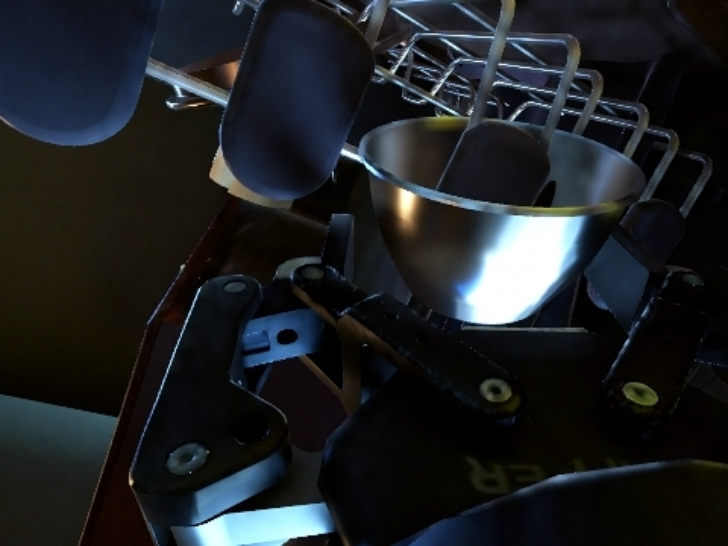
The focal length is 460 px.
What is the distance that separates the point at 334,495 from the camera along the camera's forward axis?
7.1 centimetres

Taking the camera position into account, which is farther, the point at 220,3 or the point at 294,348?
the point at 220,3

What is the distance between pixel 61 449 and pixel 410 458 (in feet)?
6.36

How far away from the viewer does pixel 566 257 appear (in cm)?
12.4

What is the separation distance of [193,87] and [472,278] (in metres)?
0.11

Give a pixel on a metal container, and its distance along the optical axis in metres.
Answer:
(414, 223), 0.129 metres

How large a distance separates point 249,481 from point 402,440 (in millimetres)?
25

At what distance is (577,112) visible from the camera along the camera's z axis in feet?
0.84

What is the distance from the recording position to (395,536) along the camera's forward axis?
62 millimetres

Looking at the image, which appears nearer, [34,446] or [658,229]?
[658,229]

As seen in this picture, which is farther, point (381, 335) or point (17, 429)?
point (17, 429)

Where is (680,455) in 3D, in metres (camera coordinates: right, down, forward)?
(0.053, 0.031, 0.072)

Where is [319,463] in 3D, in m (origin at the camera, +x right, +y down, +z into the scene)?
(-0.008, 0.033, 0.081)

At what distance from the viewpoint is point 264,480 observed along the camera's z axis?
2.93 inches

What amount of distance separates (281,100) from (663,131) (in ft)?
0.59

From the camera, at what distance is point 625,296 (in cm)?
13.5

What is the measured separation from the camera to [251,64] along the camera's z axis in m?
0.13

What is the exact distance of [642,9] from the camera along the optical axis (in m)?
0.19
